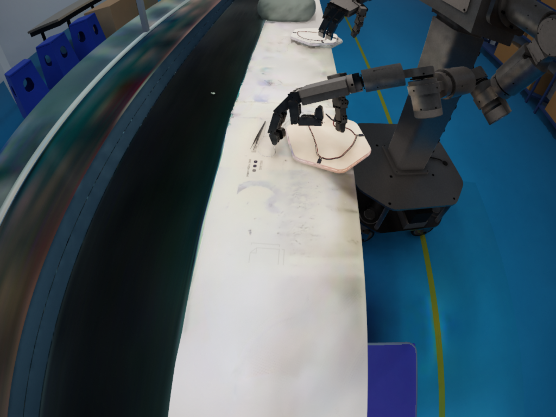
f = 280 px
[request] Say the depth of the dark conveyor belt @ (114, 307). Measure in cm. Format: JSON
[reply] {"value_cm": 47.4}
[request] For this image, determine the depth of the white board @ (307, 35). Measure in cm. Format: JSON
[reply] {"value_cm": 115.0}
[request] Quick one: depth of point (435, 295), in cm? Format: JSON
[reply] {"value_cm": 120.0}
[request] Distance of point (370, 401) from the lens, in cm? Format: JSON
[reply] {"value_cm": 53.1}
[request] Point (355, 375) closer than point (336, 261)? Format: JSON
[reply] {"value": true}
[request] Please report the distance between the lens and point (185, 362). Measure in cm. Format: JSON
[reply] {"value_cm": 42.4}
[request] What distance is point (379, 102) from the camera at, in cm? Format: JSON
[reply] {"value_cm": 210.2}
